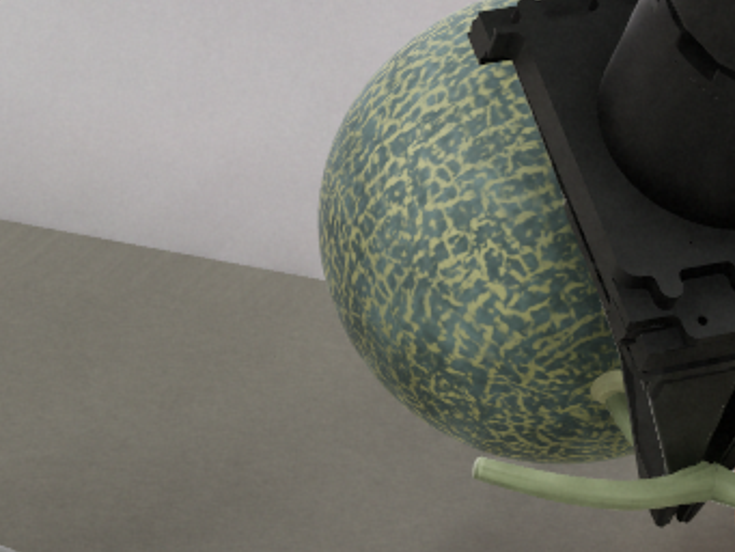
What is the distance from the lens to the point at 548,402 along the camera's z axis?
1.307 meters

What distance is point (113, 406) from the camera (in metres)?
1.568

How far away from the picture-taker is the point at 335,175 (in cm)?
132.4

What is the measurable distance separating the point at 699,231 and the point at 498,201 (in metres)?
0.088

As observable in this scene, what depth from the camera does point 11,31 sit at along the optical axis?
1671mm

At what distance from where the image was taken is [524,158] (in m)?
1.285

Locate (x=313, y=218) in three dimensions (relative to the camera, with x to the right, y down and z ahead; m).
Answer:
(-0.017, -0.018, 1.651)

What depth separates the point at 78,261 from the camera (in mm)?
1665

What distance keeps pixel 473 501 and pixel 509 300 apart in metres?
0.230

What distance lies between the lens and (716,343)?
1.208 m

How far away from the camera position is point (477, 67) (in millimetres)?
1299

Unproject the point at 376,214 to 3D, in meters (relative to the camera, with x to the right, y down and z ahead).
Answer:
(0.002, -0.015, 1.305)

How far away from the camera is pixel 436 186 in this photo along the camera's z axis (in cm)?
129.2

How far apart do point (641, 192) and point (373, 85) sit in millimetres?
131

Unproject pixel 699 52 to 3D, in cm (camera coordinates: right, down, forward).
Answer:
(7.3, -4.9, 117.4)
